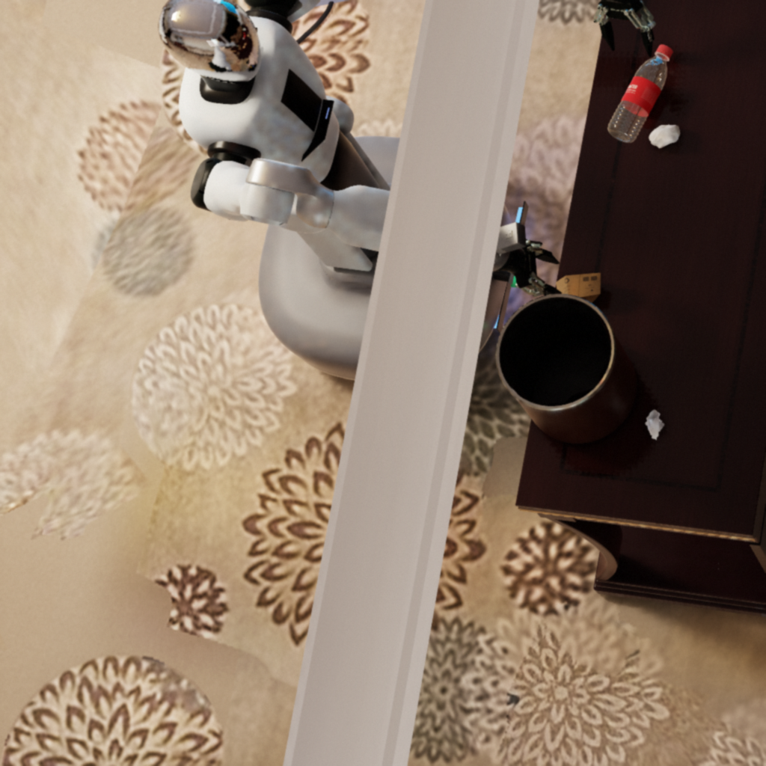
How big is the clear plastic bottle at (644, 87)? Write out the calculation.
Physical span ~ 19.4 cm
Edges: (617, 139), (663, 53)
Apparent span = sqrt((663 - 617)**2 + (139 - 53)**2) = 98 px
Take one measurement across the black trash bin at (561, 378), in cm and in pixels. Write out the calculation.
Physical span ~ 21.8 cm
Edges: (522, 406), (613, 331)
Apparent span = sqrt((613 - 522)**2 + (406 - 331)**2) = 118 px
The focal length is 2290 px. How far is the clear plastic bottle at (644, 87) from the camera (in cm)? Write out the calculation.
Distance from the camera = focal length * physical span / apparent span = 2290 * 19.4 / 98 = 453.3 cm
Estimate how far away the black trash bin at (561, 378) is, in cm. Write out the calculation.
Distance from the camera = focal length * physical span / apparent span = 2290 * 21.8 / 118 = 423.1 cm
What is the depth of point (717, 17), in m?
4.591
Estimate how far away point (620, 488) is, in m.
4.356
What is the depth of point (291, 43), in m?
4.451
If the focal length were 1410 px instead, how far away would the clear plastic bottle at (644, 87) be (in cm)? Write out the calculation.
Distance from the camera = focal length * physical span / apparent span = 1410 * 19.4 / 98 = 279.1 cm
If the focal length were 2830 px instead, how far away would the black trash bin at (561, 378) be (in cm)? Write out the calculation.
Distance from the camera = focal length * physical span / apparent span = 2830 * 21.8 / 118 = 522.8 cm
